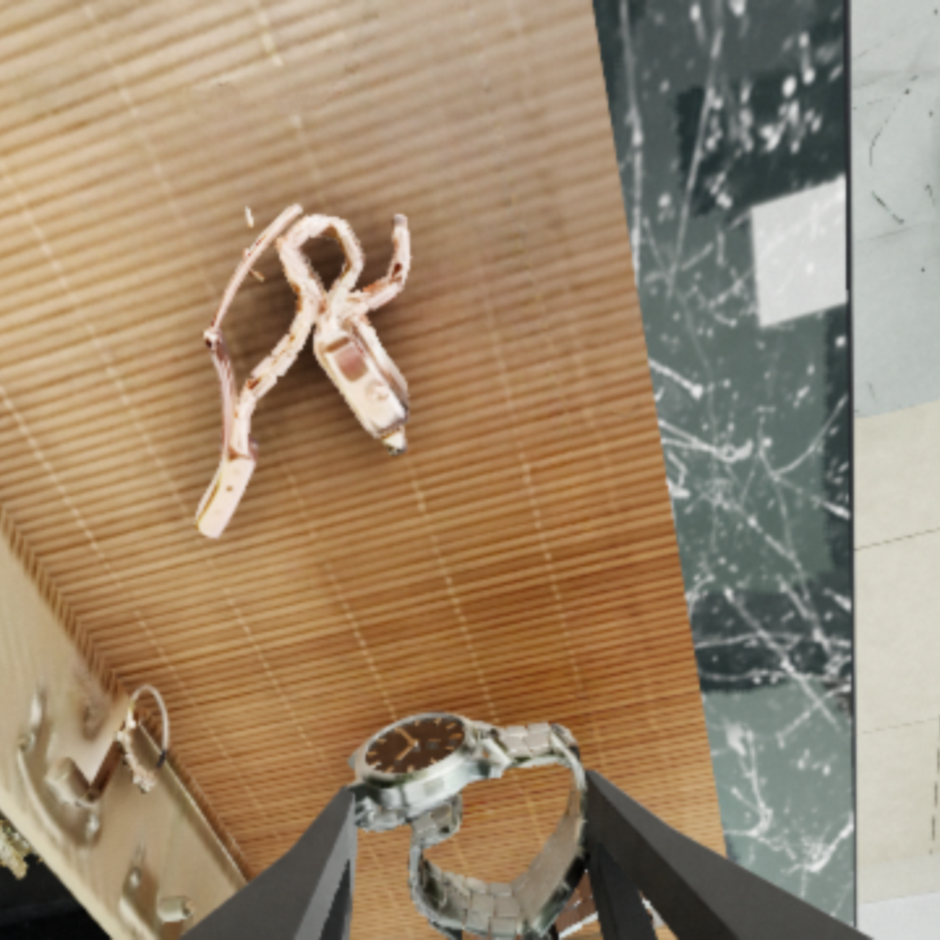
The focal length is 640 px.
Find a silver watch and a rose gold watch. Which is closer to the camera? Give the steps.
Silver watch: pixel (413, 787), depth ≈ 13.0 cm
Rose gold watch: pixel (343, 332), depth ≈ 10.7 cm
Depths: 10.7 < 13.0
Closer: rose gold watch
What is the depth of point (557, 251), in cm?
11.8
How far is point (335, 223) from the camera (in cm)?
10.6
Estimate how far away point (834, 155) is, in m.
0.11
